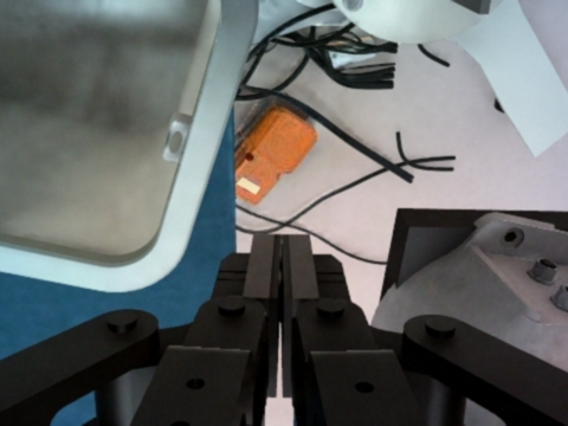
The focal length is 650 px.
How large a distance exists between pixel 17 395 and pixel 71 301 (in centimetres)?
36.9

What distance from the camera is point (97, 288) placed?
24.8cm

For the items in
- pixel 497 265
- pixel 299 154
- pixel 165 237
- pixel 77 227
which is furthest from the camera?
pixel 299 154

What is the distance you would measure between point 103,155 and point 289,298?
0.25 metres

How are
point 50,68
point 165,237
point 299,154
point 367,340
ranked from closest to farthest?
point 367,340, point 165,237, point 50,68, point 299,154

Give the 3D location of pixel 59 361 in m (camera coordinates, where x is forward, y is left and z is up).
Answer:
(0.099, 0.034, -0.023)

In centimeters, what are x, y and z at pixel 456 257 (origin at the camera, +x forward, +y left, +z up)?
(42.9, -11.3, -2.9)

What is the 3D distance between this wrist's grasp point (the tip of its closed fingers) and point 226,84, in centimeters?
8.9

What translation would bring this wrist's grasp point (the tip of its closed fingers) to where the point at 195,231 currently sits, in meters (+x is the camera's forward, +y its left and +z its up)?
(0.275, 0.058, 0.004)

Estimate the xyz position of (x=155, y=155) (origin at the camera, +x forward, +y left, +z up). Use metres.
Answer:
(0.349, 0.069, 0.031)

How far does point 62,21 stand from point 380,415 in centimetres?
33.1

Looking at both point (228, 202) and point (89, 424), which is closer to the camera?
point (89, 424)

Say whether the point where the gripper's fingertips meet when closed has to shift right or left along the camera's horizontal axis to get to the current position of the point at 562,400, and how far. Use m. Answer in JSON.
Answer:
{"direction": "right", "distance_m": 0.040}

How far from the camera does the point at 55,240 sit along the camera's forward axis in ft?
0.87

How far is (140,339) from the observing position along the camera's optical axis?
4.14 inches

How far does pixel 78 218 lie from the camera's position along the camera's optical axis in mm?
284

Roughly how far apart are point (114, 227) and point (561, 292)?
0.27 metres

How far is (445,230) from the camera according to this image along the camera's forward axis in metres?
0.43

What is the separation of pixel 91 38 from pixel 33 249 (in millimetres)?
165

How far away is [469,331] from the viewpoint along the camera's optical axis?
4.31 inches

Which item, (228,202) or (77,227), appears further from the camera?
(228,202)

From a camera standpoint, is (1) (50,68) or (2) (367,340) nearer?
(2) (367,340)

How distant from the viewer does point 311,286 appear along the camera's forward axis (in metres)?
0.13

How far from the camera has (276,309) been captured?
0.403ft

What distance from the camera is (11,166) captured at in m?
0.30

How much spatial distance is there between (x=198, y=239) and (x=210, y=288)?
4.0 centimetres

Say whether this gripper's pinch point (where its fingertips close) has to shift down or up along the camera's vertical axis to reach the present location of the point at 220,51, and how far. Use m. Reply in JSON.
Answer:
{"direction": "up", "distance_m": 0.069}
